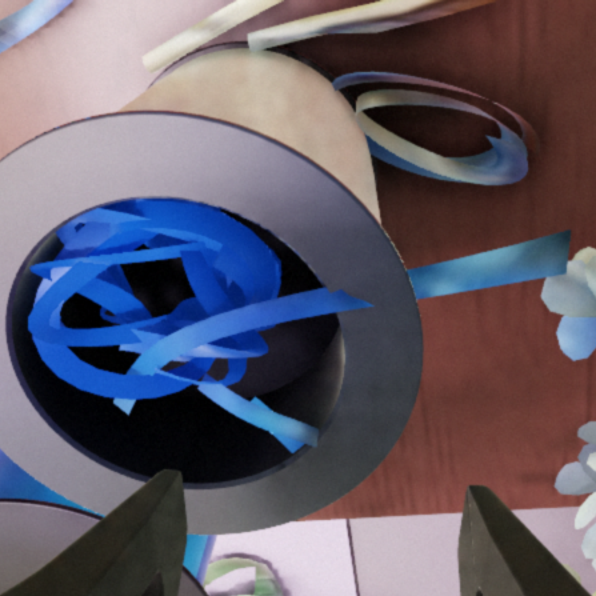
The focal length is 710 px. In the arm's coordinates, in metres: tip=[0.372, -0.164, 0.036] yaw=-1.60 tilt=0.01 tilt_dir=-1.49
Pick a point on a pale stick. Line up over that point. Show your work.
Pale stick: pixel (236, 15)
Where the gripper would land: (331, 334)
Error right in the picture: about -0.029 m
Error up in the picture: about 0.056 m
Picture right, in the arm's axes = (cos(yaw), sin(yaw)) = (cos(-1.60), sin(-1.60)) = (-0.029, -1.000)
Picture up, in the arm's axes = (-sin(yaw), cos(yaw)) = (1.000, -0.029)
Move = error right * picture right + error up * picture up = -0.029 * (-0.029, -1.000) + 0.056 * (1.000, -0.029) = (0.057, 0.027) m
Target = tip + move = (0.372, -0.164) + (0.057, 0.027) = (0.429, -0.137) m
Distance to move = sqrt(0.057^2 + 0.027^2) = 0.063 m
Lined up before moving (within 0.02 m)? 0.063 >= 0.02, so no
